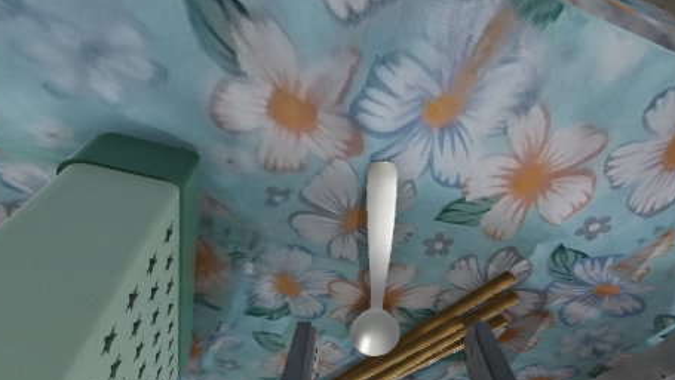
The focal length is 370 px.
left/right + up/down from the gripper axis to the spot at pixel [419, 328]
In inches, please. 1.3 right / 4.1 down
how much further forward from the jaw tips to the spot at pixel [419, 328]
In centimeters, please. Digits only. 10.6
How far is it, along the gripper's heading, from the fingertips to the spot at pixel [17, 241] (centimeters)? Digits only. 0.7
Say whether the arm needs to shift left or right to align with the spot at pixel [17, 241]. left
